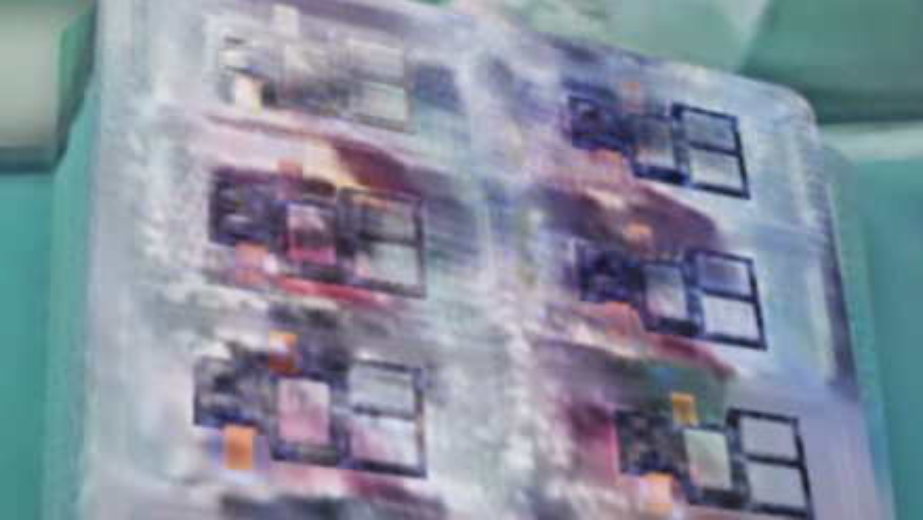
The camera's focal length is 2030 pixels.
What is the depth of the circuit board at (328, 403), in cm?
83.5
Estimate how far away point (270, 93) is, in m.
0.88
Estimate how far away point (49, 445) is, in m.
0.78
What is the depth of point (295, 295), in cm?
82.5
